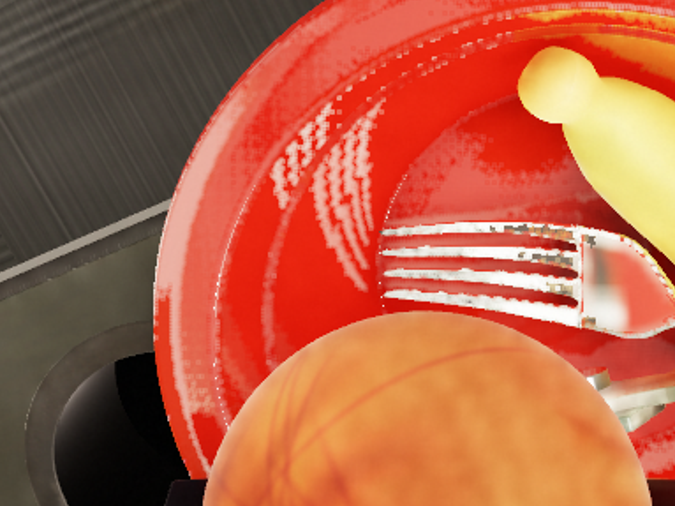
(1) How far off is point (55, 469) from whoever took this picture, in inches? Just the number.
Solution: 13
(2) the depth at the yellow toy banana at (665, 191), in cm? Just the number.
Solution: 26
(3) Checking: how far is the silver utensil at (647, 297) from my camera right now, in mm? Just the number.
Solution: 269
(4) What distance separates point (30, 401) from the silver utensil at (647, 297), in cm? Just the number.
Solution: 17
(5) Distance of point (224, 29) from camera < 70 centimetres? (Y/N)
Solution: N
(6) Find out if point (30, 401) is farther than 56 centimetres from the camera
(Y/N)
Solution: N
